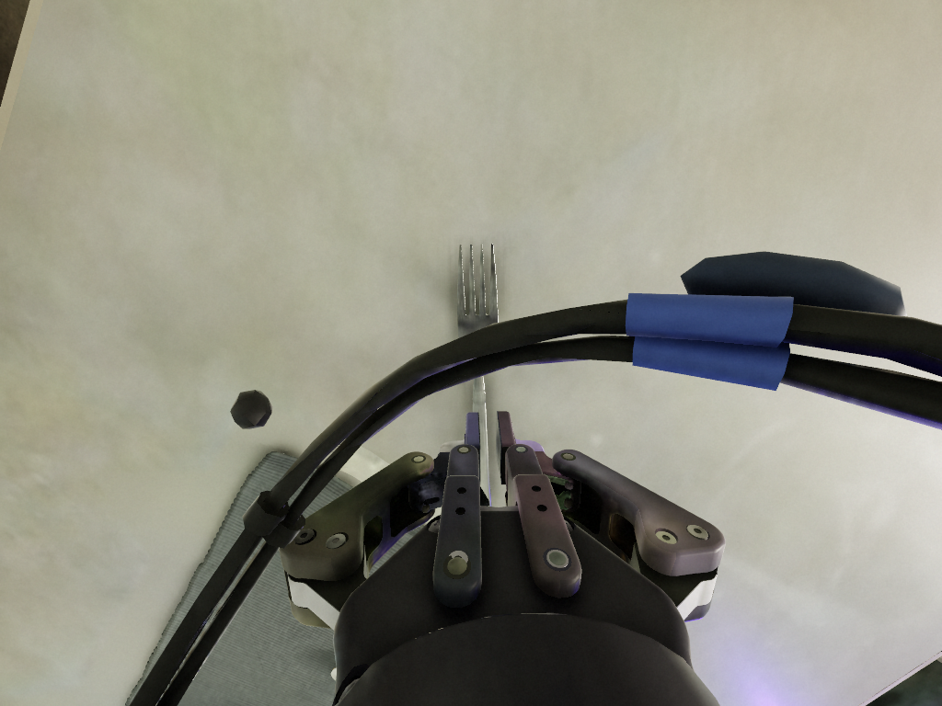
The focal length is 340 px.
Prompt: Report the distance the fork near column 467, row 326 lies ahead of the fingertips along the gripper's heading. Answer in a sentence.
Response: Counting only the direction the gripper points, the fork near column 467, row 326 is ahead of the jaw tips by 4 centimetres.

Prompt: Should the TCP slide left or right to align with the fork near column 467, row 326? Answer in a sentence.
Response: The lateral correction needed for the fork near column 467, row 326 is to the left.

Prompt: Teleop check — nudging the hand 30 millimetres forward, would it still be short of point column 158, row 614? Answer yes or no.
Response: yes

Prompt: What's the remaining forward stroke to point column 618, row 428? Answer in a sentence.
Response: Ignoring sideways offset, point column 618, row 428 is ahead of the fingertips along the gripper's pointing direction by 4 centimetres.

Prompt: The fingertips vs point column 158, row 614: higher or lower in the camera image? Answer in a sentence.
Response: The fingertips are higher in the camera image.

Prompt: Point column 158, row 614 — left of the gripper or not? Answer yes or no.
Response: yes

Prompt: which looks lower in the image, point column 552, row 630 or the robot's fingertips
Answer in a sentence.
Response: Point column 552, row 630 is lower in the image.

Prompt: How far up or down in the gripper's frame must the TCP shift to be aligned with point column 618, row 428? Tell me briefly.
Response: Go 2 centimetres down.

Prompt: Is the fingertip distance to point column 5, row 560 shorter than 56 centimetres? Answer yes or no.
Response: yes

